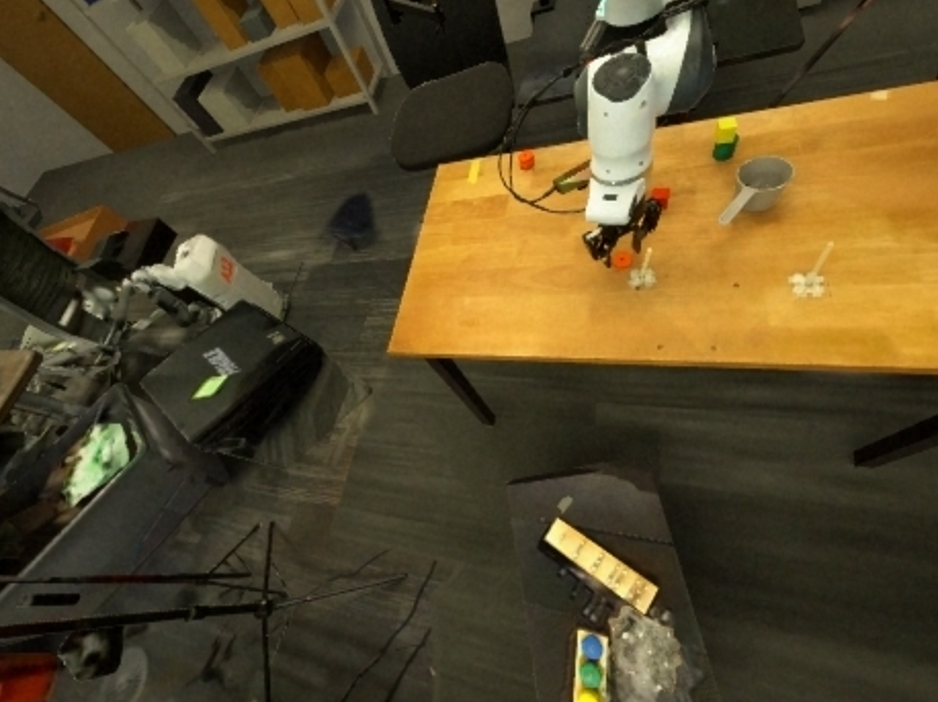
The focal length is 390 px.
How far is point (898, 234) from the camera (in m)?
0.653
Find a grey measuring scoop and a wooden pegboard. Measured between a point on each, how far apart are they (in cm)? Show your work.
Grey measuring scoop: at (758, 172), depth ~ 75.5 cm
Wooden pegboard: at (603, 563), depth ~ 78.9 cm
Offset across the image ~ 81.7 cm
Depth offset = 78.9 - 75.5 = 3.4 cm
Total distance = sqrt(offset across the image**2 + depth offset**2) = sqrt(81.7**2 + 3.4**2) = 81.8 cm
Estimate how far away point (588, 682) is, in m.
0.703
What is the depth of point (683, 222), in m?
0.793
